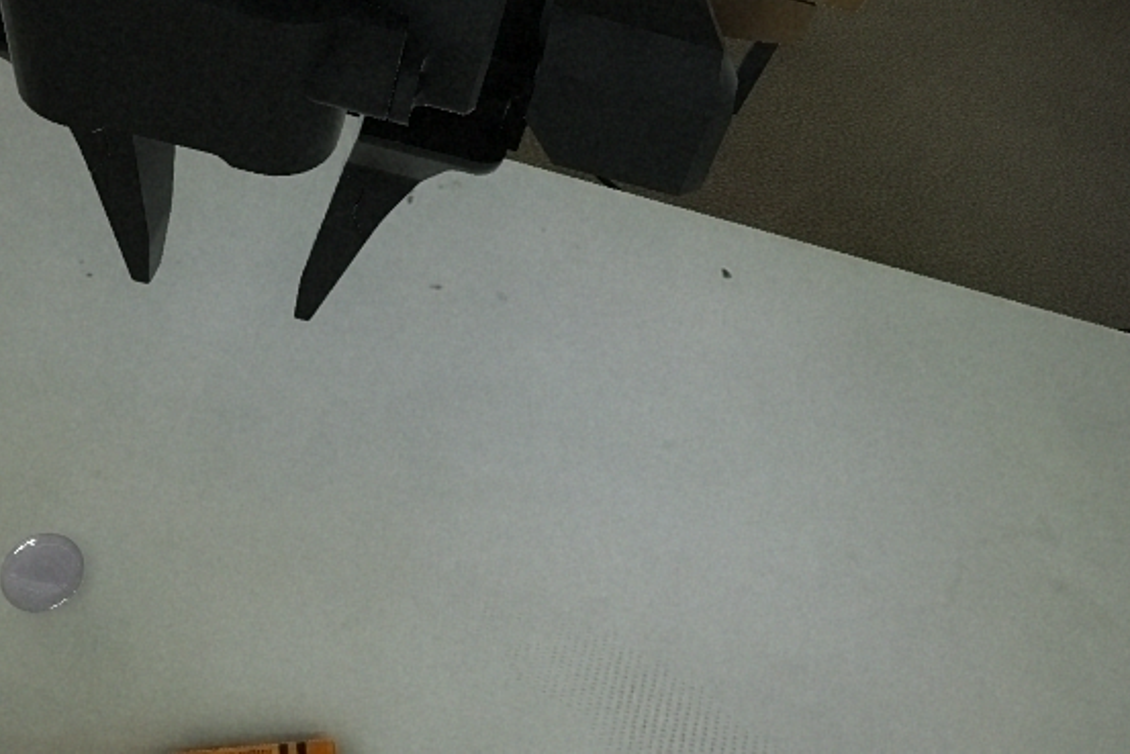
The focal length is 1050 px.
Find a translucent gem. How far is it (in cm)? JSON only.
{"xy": [37, 562], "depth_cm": 25.4}
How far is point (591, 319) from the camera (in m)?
0.346
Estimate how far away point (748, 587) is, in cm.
30.5
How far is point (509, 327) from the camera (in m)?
0.337
